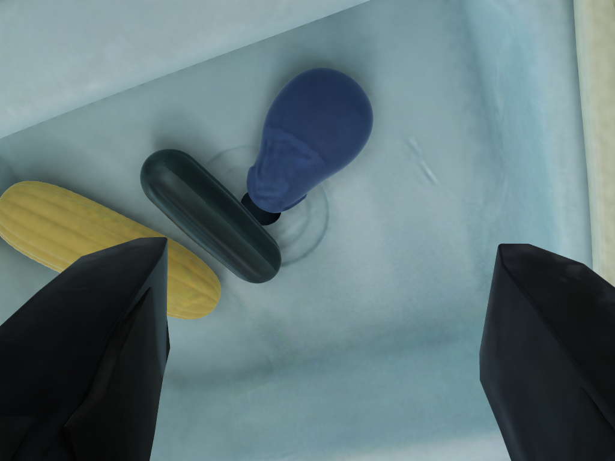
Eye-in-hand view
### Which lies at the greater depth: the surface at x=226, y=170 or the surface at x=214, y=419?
The surface at x=214, y=419

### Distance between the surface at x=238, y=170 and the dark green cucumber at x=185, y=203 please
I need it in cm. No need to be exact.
Around 3cm

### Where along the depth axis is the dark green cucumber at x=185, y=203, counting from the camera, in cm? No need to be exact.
Around 20cm

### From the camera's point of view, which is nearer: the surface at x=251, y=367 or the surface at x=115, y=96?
The surface at x=115, y=96

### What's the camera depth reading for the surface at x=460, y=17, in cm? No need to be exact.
Around 17cm

